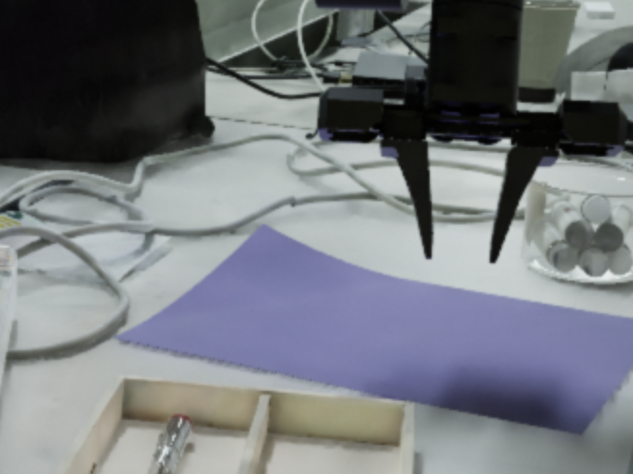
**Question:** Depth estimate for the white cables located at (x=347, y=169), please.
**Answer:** around 1.53 m

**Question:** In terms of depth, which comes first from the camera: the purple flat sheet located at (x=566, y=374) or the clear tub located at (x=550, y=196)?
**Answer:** the purple flat sheet

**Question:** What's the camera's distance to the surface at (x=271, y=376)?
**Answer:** around 1.08 m

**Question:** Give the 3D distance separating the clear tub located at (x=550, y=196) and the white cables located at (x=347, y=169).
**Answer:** around 0.26 m

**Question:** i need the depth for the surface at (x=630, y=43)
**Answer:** around 2.02 m

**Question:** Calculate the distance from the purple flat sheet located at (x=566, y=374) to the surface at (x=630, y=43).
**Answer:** around 0.98 m

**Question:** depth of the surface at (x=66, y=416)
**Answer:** around 0.98 m

